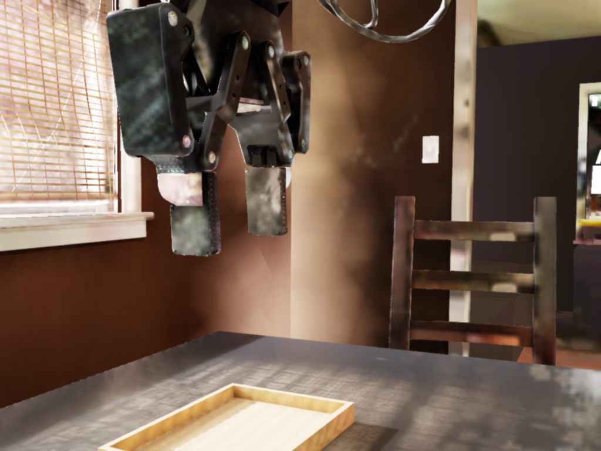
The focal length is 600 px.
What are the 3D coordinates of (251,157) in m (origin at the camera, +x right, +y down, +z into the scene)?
(-0.027, -0.038, 0.334)

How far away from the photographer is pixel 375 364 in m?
1.03

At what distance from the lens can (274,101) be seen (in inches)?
12.04

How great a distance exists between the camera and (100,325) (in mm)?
1732

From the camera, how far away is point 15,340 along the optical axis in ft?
4.85

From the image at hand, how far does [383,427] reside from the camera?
746 mm

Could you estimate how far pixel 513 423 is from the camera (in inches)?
29.72

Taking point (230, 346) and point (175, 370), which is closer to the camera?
point (175, 370)

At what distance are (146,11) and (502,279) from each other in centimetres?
141.2

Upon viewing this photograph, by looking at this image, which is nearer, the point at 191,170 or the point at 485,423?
the point at 191,170

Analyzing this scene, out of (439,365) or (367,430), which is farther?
(439,365)

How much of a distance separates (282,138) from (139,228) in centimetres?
160.4

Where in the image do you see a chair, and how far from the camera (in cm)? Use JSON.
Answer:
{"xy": [402, 295], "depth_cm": 153.9}

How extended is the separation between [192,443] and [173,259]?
137.5 cm

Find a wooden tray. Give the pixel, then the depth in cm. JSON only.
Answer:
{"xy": [256, 396], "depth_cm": 83.0}

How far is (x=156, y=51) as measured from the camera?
0.750ft

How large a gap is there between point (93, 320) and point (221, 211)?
71.8cm

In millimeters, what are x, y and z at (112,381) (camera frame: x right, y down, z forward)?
(-302, 250, 959)

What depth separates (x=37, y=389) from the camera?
5.053 feet
